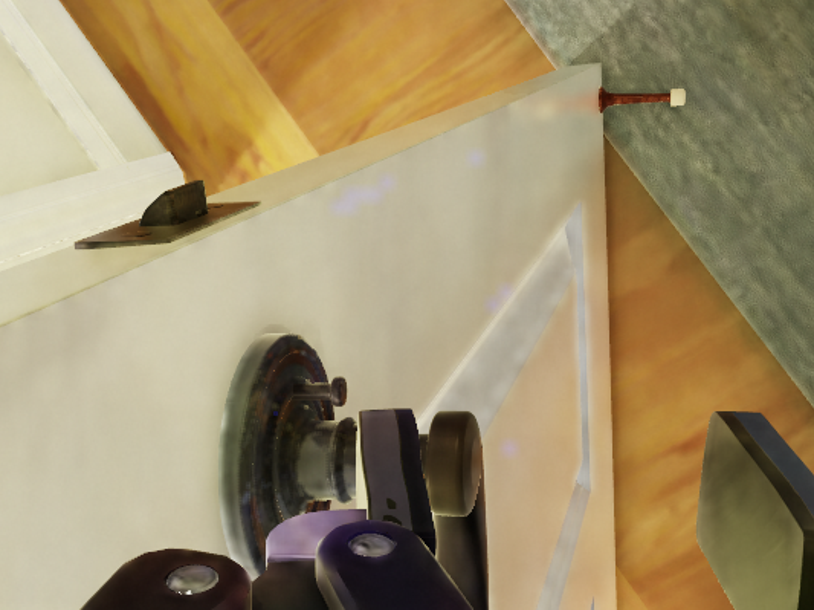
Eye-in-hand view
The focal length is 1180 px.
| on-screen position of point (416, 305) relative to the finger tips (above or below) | above |
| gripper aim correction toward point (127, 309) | left: 7.3 cm, up: 0.5 cm |
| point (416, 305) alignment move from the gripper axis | left: 0.1 cm, down: 5.6 cm |
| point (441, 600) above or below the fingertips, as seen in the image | below |
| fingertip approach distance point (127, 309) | 6.8 cm |
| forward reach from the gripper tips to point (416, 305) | 27.1 cm |
